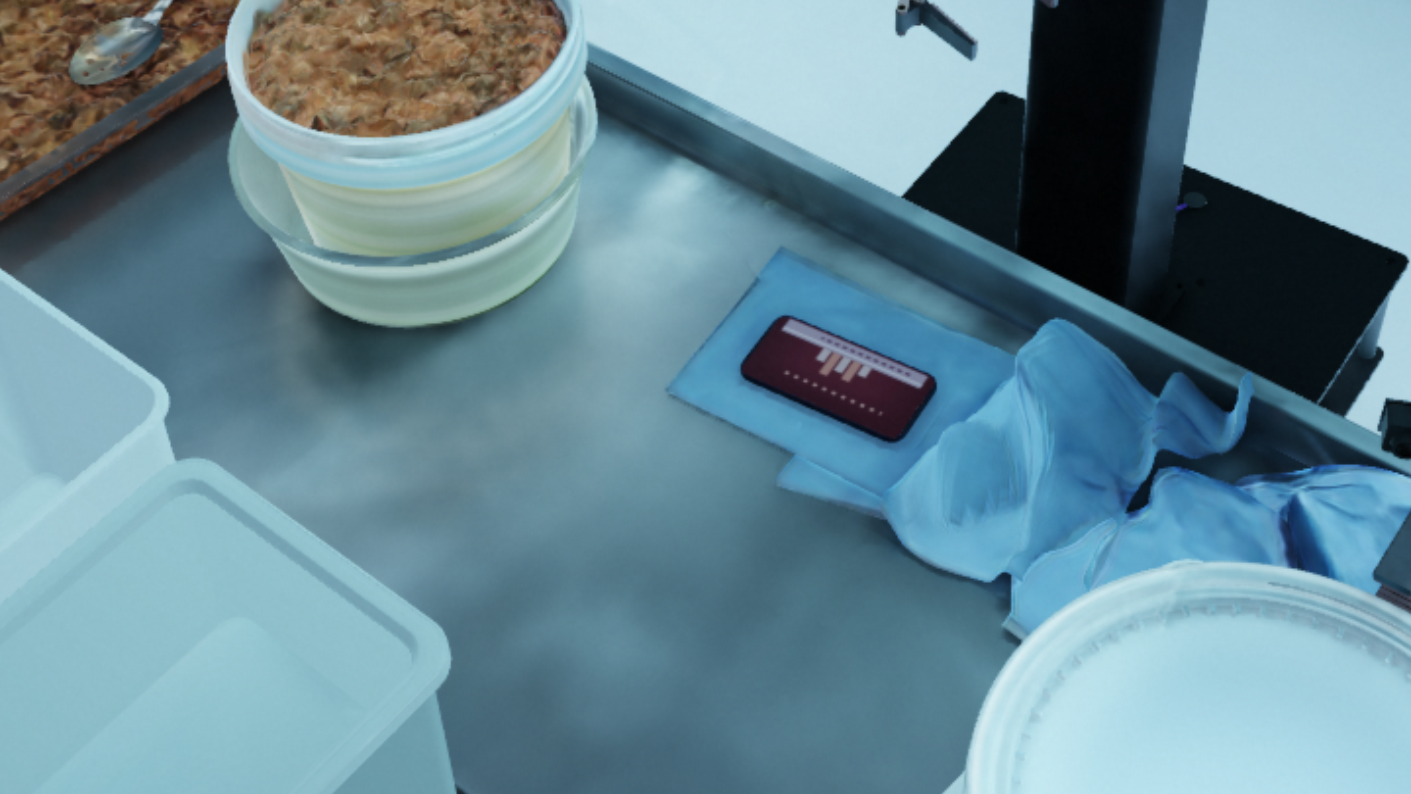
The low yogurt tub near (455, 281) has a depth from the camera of 162 centimeters.
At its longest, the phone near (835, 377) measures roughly 14 centimeters.
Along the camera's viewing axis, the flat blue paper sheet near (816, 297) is 166 centimeters out.
